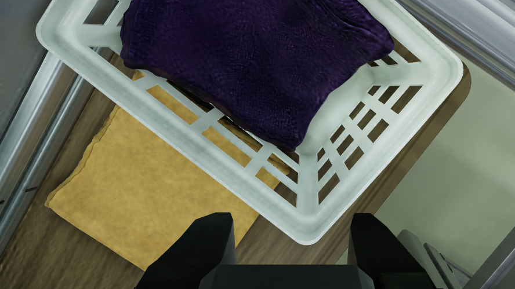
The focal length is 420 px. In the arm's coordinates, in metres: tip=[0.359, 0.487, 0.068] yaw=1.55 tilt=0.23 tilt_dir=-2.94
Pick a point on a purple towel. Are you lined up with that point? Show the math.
Purple towel: at (262, 55)
Going straight down, the gripper lands at: (300, 175)
Error right in the image ≈ -0.019 m
Error up in the image ≈ 0.060 m
Image right, in the arm's axes = (cos(yaw), sin(yaw)) = (cos(1.55), sin(1.55)) = (0.021, 1.000)
Image up, in the arm's axes = (-sin(yaw), cos(yaw)) = (-1.000, 0.021)
Move = error right · image right + error up · image up = -0.019 · (0.021, 1.000) + 0.060 · (-1.000, 0.021) = (-0.060, -0.018) m
New position = tip + move = (0.359, 0.487) + (-0.060, -0.018) = (0.299, 0.469) m
Length of the move = √((-0.060)² + (-0.018)²) = 0.063 m
Lined up (within 0.02 m)? 0.063 ≥ 0.02, so no
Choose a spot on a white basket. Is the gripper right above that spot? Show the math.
White basket: at (71, 49)
Going straight down, the gripper lands at: (300, 175)
Error right in the image ≈ -0.097 m
Error up in the image ≈ 0.061 m
Image right, in the arm's axes = (cos(yaw), sin(yaw)) = (cos(1.55), sin(1.55)) = (0.021, 1.000)
Image up, in the arm's axes = (-sin(yaw), cos(yaw)) = (-1.000, 0.021)
Move = error right · image right + error up · image up = -0.097 · (0.021, 1.000) + 0.061 · (-1.000, 0.021) = (-0.063, -0.096) m
New position = tip + move = (0.359, 0.487) + (-0.063, -0.096) = (0.296, 0.391) m
Length of the move = √((-0.063)² + (-0.096)²) = 0.115 m
Lined up (within 0.02 m)? 0.115 ≥ 0.02, so no
